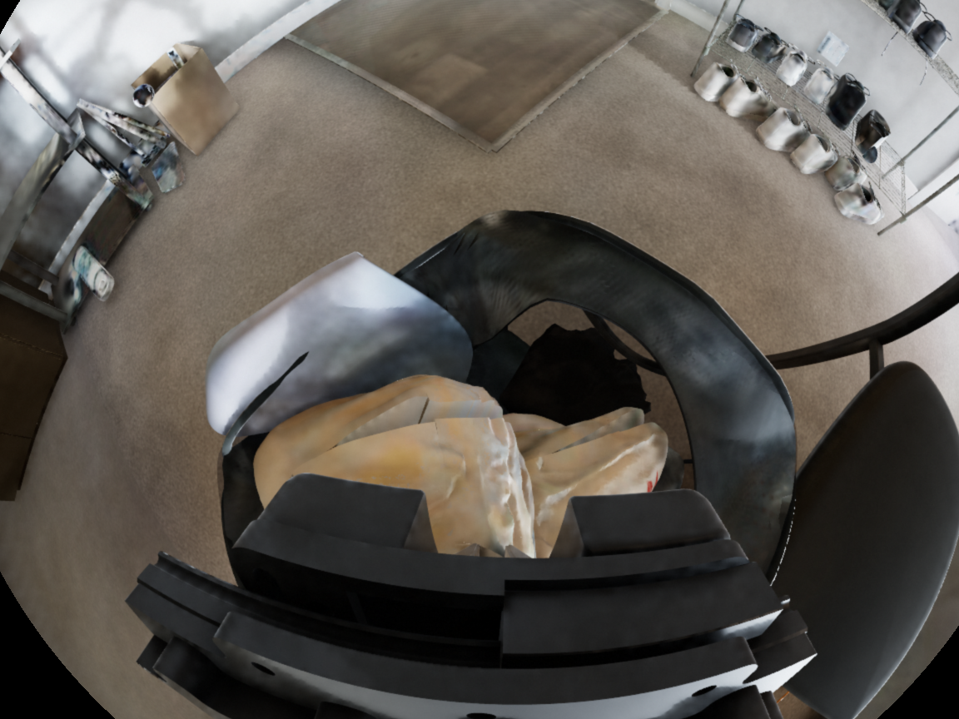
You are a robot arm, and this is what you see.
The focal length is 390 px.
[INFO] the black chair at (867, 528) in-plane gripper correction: right: 398 mm, then down: 160 mm
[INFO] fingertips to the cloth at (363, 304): 149 mm
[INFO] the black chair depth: 228 mm
